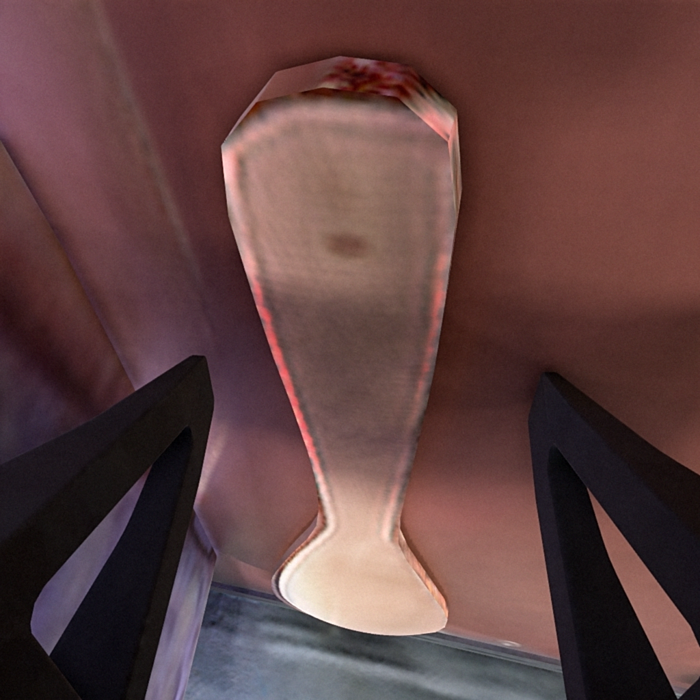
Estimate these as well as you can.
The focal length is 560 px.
The approach depth from the fingertips to the point at column 384, row 546 is about 2 cm.
Only counting the approach direction, the point at column 361, row 526 is forward of the fingertip plane by 2 cm.
To grasp the point at column 83, row 366, the jaws have to slide left.
